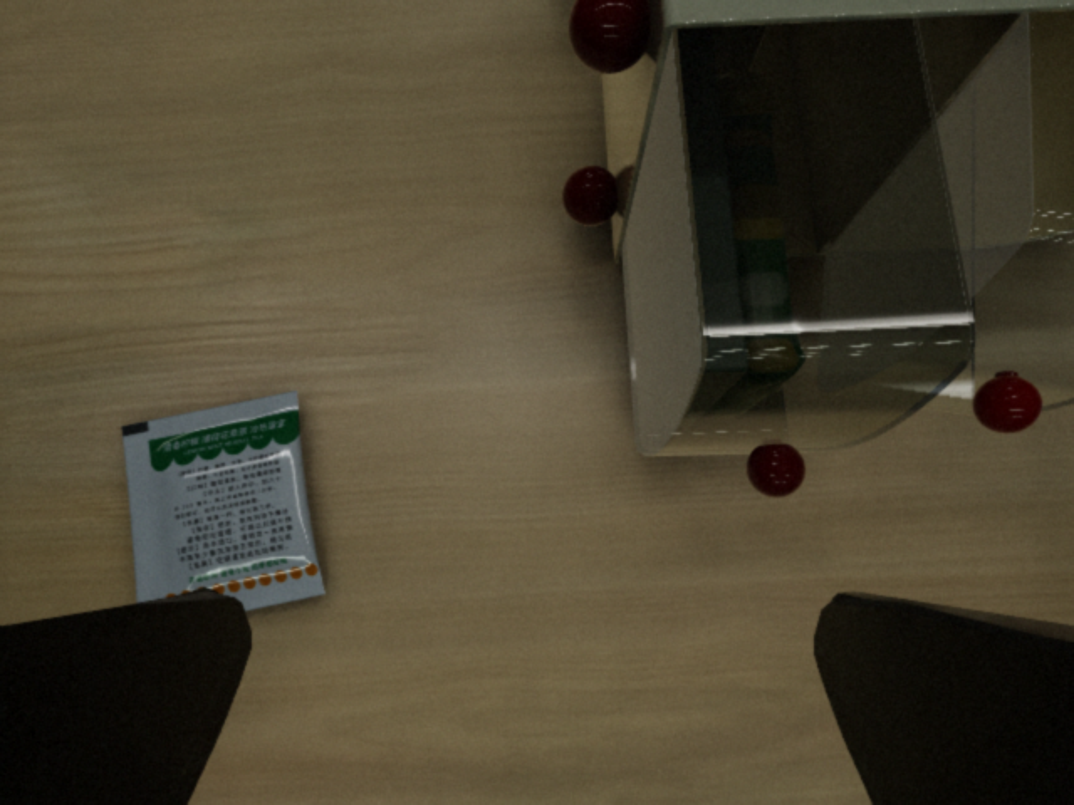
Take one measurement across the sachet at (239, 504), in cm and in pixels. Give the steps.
Real size ≈ 6.8 cm
Edge pixels: (131, 520), (306, 495)
Size in the image = √((306 - 131)² + (520 - 495)²) = 177 px
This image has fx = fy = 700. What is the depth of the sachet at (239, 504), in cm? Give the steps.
Depth = focal length · real size / size in the image = 700 · 6.8 / 177 = 26.9 cm
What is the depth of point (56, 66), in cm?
31.1
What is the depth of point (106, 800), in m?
0.073
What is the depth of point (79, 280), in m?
0.290
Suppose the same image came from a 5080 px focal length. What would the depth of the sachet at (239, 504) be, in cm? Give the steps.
Depth = focal length · real size / size in the image = 5080 · 6.8 / 177 = 195.2 cm
